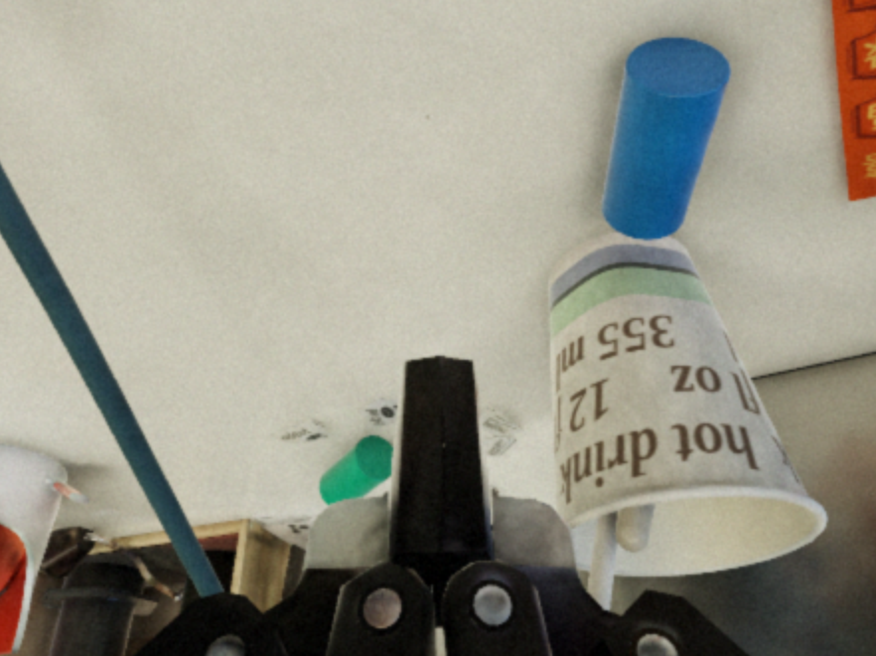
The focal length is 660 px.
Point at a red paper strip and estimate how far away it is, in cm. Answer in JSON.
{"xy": [871, 60], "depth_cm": 20.3}
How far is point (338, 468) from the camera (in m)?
0.422
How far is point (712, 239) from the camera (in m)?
0.276
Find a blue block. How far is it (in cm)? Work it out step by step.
Location: (670, 164)
Opposite edges: (625, 235), (687, 38)
Size in pixels = sqrt((687 - 625)^2 + (235 - 38)^2) = 207 px
True size: about 6.6 cm
Distance from the camera = focal length * true size / size in pixels = 660 * 6.6 / 207 = 21.0 cm
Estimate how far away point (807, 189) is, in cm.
25.4
